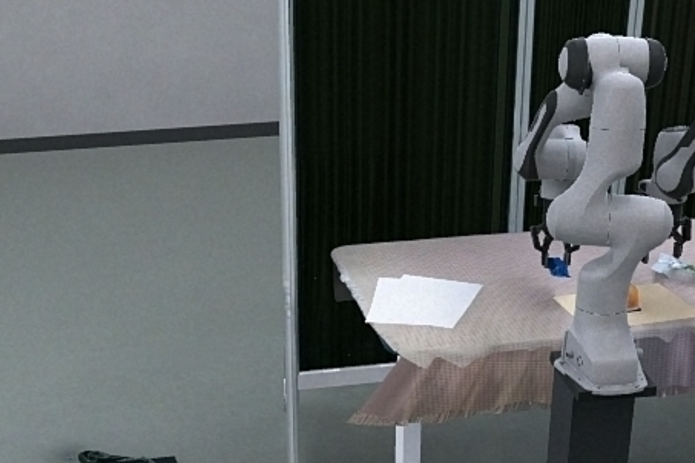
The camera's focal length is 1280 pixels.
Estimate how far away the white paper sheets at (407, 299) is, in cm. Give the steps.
True size ~ 24.2 cm
Opposite edges: (372, 297), (469, 304)
Size in pixels = sqrt((469 - 372)**2 + (304 - 297)**2) = 97 px
Depth = focal length * true size / size in pixels = 1280 * 24.2 / 97 = 319.3 cm
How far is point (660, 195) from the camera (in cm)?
307.7
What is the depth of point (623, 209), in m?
2.63
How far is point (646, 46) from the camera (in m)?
2.63
